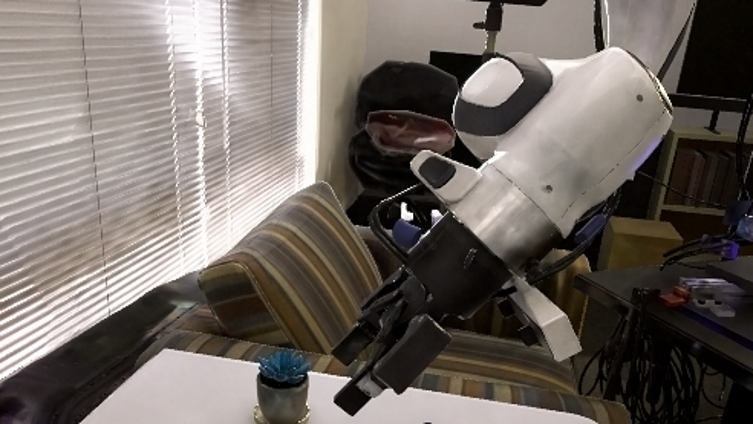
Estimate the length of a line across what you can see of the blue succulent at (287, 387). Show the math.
Actual size ≈ 5.7 cm
Opposite edges: (257, 385), (307, 389)
Apparent size = sqrt((307 - 257)^2 + (389 - 385)^2) = 50 px
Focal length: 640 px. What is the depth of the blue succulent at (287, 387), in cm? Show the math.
Depth = focal length * actual size / apparent size = 640 * 5.7 / 50 = 73.0 cm
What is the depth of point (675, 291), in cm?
97.5
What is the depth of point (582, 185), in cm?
47.2
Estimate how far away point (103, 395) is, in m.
1.185
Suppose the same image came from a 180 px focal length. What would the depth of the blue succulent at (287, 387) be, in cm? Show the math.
Depth = focal length * actual size / apparent size = 180 * 5.7 / 50 = 20.5 cm
